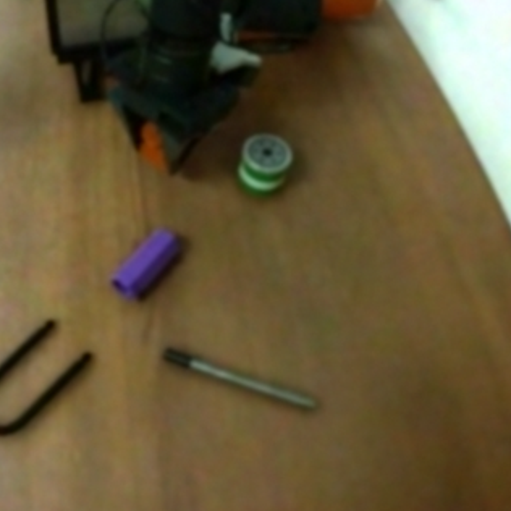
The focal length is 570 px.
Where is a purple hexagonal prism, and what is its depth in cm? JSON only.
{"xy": [130, 278], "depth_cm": 48.3}
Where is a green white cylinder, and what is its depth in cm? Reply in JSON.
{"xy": [262, 173], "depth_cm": 54.0}
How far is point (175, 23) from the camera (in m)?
0.403
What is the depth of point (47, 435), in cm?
42.3
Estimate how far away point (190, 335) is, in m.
0.482
